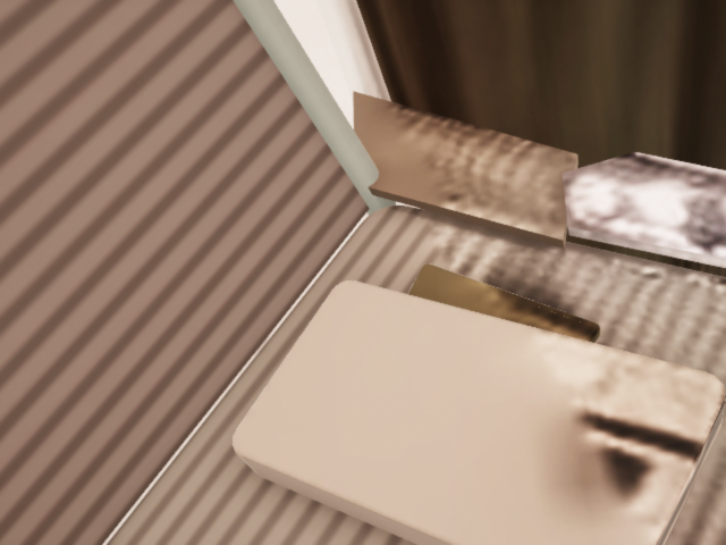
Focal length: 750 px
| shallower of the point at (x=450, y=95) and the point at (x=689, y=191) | The point at (x=689, y=191). |
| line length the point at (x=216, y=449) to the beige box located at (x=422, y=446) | 11 centimeters. |
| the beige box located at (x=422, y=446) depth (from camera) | 29 centimeters. |
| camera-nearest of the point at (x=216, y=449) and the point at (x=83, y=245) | The point at (x=83, y=245). |
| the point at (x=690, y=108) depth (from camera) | 47 centimeters. |
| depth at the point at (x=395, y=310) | 33 centimeters. |
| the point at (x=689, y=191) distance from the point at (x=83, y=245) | 26 centimeters. |
